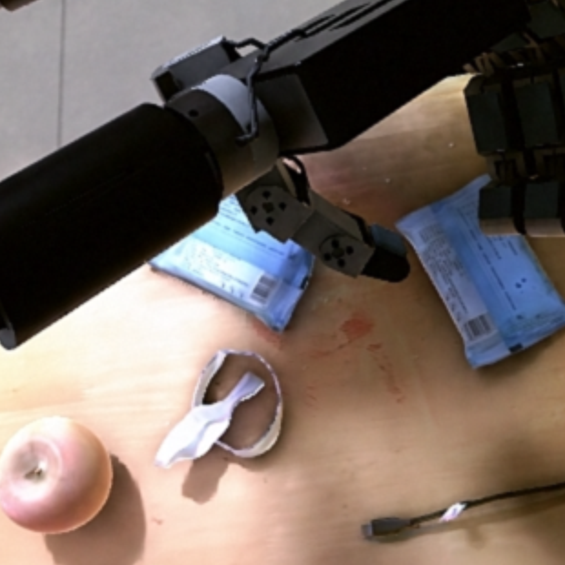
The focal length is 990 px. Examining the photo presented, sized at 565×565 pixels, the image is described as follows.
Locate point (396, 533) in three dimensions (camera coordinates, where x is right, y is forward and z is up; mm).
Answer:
(74, 638, -161)

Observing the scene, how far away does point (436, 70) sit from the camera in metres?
0.378

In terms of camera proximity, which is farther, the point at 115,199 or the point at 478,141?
the point at 478,141

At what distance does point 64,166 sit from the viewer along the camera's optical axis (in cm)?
33.7

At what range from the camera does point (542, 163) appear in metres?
0.496

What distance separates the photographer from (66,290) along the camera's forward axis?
332 mm

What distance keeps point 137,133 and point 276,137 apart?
0.056 metres

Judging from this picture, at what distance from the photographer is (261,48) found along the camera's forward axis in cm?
42.9

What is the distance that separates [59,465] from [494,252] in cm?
31.7

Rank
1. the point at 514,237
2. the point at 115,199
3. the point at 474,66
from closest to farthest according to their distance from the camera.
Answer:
the point at 115,199 → the point at 474,66 → the point at 514,237

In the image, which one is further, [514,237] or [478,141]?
[514,237]

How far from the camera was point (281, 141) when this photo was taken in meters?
0.377

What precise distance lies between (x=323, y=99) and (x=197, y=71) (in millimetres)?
118

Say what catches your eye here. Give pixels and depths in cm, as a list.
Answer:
- black usb cable [369,529]: 64.5 cm
- apple [68,465]: 65.0 cm
- blue wipes pack [472,272]: 66.1 cm

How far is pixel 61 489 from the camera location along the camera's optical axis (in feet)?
2.115

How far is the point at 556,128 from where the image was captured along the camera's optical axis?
18.62 inches

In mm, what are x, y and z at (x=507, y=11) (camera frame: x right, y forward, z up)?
(92, 398, 110)

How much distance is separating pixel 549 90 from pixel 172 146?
21.1 cm
